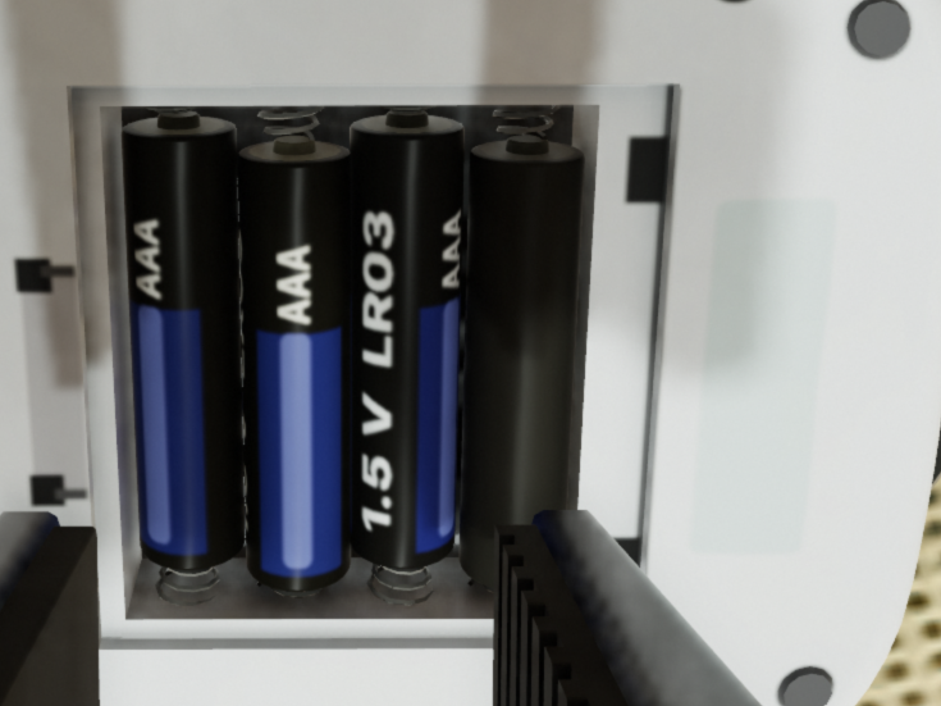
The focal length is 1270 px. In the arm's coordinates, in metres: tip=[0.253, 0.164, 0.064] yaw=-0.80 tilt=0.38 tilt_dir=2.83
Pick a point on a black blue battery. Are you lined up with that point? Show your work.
Black blue battery: pixel (188, 187)
Where the gripper would land: (405, 483)
Offset right in the image: about -0.018 m
Offset up in the image: about 0.029 m
Image right, in the arm's axes = (cos(yaw), sin(yaw)) = (cos(-0.80), sin(-0.80)) = (0.697, -0.717)
Image up, in the arm's axes = (-sin(yaw), cos(yaw)) = (0.717, 0.697)
Move = offset right * image right + offset up * image up = -0.018 * (0.697, -0.717) + 0.029 * (0.717, 0.697) = (0.008, 0.033) m
Target = tip + move = (0.253, 0.164) + (0.008, 0.033) = (0.261, 0.197) m
Distance to move = sqrt(0.008^2 + 0.033^2) = 0.034 m
Lined up (within 0.02 m)? 0.034 >= 0.02, so no
